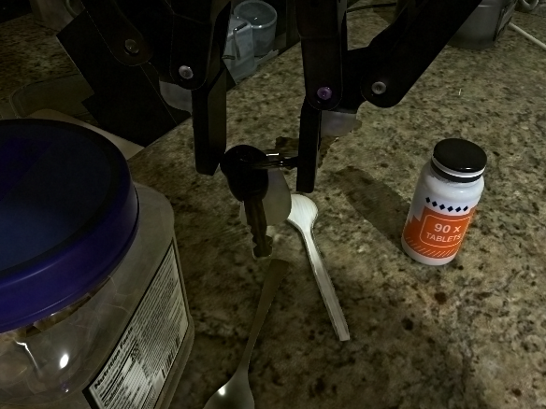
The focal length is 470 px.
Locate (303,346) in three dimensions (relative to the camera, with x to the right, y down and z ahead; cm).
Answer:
(2.3, 10.5, 34.6)

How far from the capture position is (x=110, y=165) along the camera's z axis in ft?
0.724

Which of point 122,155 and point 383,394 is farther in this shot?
point 383,394

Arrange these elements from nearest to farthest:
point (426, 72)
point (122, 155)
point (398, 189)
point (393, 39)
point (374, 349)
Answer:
point (393, 39) < point (122, 155) < point (374, 349) < point (398, 189) < point (426, 72)

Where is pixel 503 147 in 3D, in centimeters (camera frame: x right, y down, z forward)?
(27.2, -6.8, 54.1)

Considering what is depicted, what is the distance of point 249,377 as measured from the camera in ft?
1.076

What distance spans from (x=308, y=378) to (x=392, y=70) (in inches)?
9.68

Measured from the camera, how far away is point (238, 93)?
2.024 ft

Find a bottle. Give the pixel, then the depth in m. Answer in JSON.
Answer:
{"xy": [449, 217], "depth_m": 0.362}

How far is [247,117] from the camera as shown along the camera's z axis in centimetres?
57.6

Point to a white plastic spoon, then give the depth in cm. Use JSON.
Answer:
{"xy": [307, 211], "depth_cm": 43.4}

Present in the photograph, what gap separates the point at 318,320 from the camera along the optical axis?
0.362 metres

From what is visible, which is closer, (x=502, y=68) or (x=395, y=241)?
(x=395, y=241)

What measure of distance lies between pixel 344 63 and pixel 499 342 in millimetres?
287

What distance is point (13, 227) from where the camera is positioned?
19.1cm

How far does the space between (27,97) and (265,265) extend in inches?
23.77

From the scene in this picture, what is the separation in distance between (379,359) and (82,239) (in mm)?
235

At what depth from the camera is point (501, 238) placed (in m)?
0.430

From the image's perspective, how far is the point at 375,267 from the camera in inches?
15.85
